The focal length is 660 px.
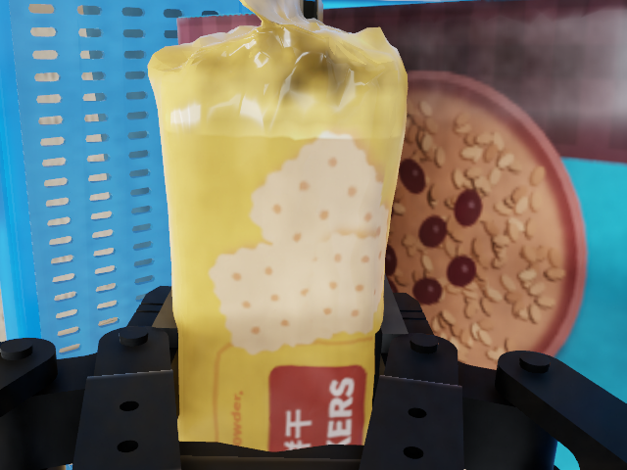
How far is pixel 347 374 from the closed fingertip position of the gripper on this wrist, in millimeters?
36

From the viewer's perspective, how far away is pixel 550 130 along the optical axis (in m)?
0.151

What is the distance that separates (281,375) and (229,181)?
3.8 cm

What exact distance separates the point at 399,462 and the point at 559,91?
10.2cm

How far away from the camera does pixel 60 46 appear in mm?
232

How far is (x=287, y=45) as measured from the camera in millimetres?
107

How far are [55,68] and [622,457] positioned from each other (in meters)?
0.215

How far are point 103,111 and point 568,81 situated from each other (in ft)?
0.555

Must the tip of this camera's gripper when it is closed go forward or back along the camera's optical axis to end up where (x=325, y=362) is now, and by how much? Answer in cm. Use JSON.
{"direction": "back", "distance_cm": 3.5}

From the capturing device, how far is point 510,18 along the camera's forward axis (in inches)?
5.97

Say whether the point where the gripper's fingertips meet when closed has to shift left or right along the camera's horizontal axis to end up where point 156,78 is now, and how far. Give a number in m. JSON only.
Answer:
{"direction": "left", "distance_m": 0.020}

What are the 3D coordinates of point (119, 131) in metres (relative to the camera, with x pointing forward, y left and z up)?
(0.253, 0.075, 0.040)

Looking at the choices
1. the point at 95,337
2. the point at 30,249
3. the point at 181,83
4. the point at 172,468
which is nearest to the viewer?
the point at 172,468

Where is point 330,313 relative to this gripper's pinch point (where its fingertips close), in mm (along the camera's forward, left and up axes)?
(-38, -10, 5)

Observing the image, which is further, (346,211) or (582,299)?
(582,299)

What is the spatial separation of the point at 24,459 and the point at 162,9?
7.38 inches

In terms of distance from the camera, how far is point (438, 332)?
0.183 metres

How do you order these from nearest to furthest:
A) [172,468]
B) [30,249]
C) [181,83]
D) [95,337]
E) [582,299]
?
1. [172,468]
2. [181,83]
3. [582,299]
4. [30,249]
5. [95,337]

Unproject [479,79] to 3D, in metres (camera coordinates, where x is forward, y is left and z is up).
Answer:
(0.160, -0.040, 0.038)

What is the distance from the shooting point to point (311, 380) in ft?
0.408

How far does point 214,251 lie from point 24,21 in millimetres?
153

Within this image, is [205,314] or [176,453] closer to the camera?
[176,453]

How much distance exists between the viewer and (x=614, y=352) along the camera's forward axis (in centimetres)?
15.2

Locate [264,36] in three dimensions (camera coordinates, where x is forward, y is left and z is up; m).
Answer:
(0.106, 0.008, 0.032)

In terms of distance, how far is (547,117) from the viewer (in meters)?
0.151

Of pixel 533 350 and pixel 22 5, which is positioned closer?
pixel 533 350

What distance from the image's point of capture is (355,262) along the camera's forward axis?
0.118 metres
